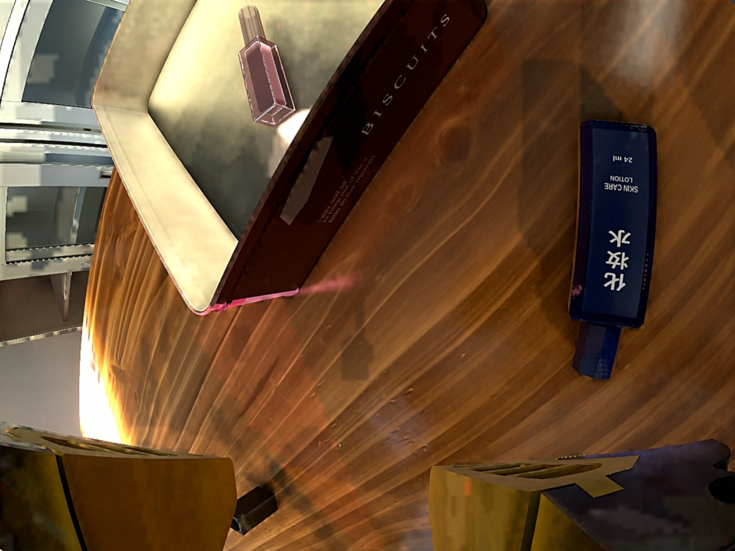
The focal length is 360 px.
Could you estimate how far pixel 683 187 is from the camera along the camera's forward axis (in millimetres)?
96

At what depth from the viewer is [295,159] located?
4.58 inches

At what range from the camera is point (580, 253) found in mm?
104

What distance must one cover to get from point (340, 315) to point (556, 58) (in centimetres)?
15.3

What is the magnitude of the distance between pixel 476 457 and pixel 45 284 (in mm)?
1837

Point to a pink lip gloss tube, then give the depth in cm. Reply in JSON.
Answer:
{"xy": [269, 85], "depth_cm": 16.3}

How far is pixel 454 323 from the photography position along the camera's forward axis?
0.150m

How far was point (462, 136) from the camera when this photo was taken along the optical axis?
13.9cm

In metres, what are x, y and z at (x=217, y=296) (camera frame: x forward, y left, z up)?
(0.137, 0.060, -0.008)

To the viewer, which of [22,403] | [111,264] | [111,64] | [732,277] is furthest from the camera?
[22,403]

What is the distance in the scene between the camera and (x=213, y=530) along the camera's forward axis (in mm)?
62

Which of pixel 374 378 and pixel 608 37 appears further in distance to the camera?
pixel 374 378

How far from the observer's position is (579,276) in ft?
0.345

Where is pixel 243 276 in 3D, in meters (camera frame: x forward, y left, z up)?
(0.141, 0.050, 0.000)

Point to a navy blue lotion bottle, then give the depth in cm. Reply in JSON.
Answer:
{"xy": [623, 194], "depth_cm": 9.3}

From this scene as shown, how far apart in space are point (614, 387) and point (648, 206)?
73 millimetres

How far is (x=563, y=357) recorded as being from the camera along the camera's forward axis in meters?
0.127

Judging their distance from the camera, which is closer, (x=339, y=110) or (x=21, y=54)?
(x=339, y=110)

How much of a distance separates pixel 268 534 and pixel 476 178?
0.994 feet
